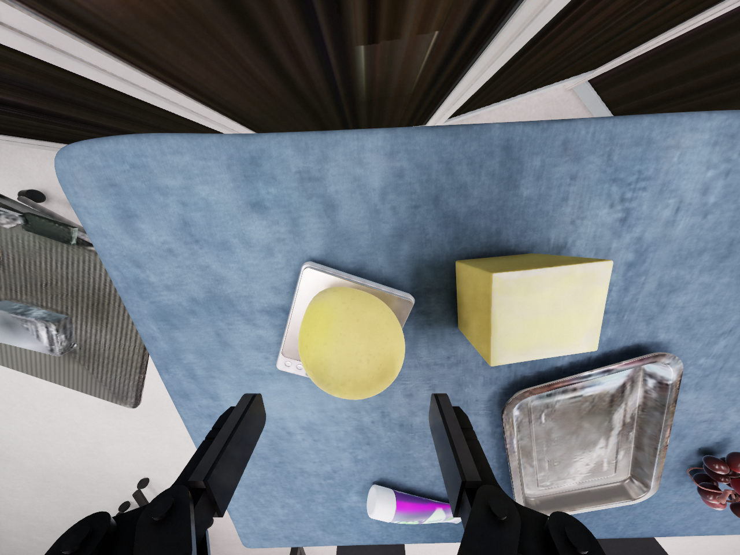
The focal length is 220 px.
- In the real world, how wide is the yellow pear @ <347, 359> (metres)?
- Something like 0.071 m.
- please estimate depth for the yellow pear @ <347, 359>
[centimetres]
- Looks like 12.6 cm.
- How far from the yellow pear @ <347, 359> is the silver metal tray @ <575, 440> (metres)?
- It comes to 0.357 m.
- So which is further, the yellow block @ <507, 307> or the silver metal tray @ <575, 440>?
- Looks like the silver metal tray.
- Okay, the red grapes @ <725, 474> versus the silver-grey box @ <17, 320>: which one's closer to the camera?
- The red grapes is nearer.
